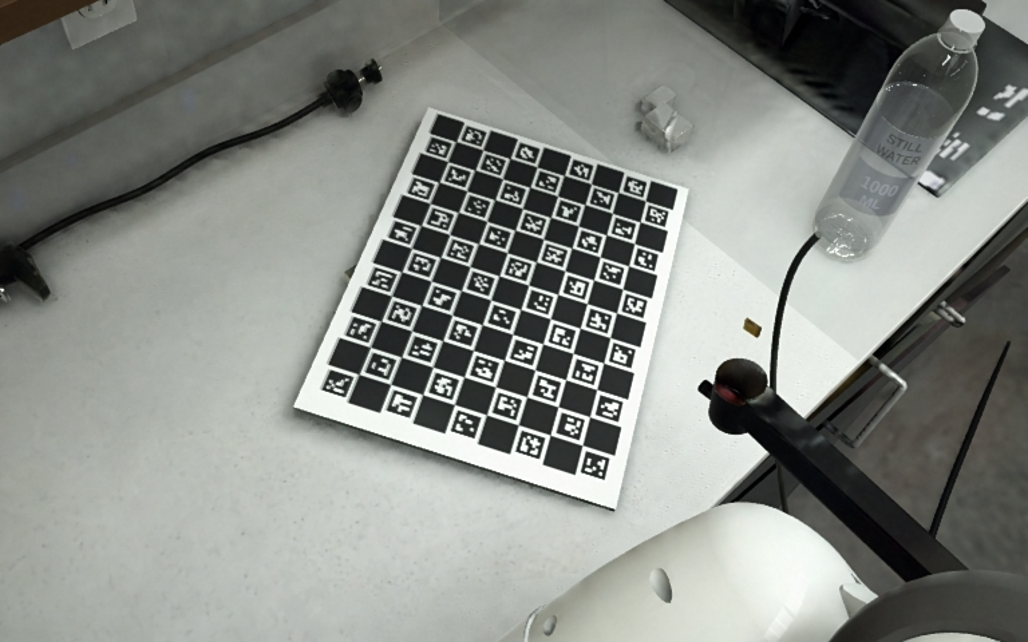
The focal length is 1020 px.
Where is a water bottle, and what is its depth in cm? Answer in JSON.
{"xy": [880, 149], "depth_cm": 93.8}
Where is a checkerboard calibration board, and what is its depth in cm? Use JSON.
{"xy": [513, 379], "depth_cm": 93.9}
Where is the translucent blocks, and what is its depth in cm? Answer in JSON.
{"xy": [659, 100], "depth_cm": 114.7}
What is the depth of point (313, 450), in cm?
89.7
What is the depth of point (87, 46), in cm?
89.7
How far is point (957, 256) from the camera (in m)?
1.090
